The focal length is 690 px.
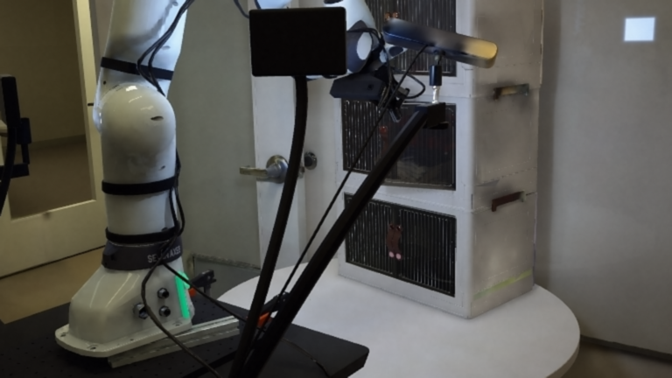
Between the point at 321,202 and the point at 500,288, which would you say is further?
the point at 321,202

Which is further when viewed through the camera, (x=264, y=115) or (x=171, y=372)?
(x=264, y=115)

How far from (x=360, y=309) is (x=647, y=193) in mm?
785

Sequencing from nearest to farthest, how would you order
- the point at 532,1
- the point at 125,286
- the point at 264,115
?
the point at 125,286 < the point at 532,1 < the point at 264,115

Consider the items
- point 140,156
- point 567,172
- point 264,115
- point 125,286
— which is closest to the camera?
point 140,156

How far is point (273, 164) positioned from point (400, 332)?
803 millimetres

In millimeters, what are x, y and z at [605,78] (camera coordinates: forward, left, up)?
(1762, -684, 281)

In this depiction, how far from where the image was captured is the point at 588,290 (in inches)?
74.49

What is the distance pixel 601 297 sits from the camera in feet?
6.153

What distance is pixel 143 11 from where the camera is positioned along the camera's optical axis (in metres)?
1.018

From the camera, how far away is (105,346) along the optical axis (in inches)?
40.77

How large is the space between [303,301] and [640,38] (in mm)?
1261

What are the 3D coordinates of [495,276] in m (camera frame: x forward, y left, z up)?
(1.718, -0.395, -0.218)

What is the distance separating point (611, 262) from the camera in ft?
6.048

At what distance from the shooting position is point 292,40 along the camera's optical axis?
90.5 cm

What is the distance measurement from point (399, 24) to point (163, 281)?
0.540 metres

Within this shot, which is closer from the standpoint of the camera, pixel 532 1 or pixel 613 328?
pixel 532 1

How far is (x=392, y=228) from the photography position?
5.921 feet

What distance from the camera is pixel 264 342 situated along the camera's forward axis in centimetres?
84.4

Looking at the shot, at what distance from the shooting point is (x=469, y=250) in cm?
163.8

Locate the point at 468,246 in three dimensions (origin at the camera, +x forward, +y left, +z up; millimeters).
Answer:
(1635, -312, -135)

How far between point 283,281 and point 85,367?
948mm

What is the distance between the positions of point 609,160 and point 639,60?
260mm
